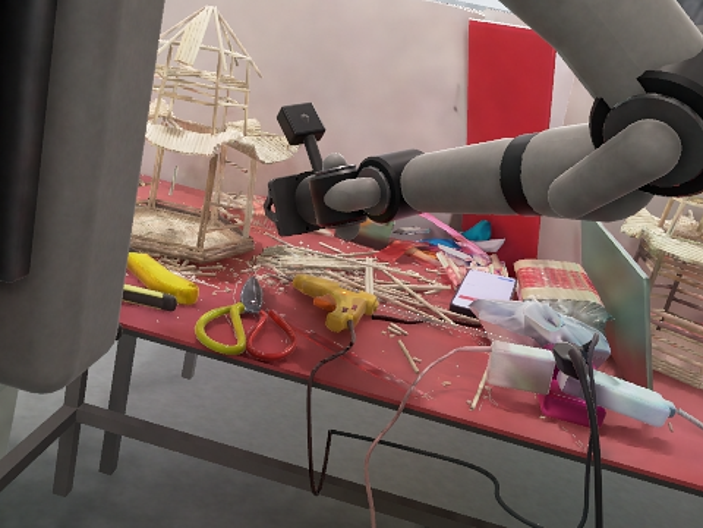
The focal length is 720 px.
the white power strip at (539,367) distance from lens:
0.720 metres
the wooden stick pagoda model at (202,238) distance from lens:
0.923 metres
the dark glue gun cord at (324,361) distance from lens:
0.700 metres
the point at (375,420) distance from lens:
2.149 metres
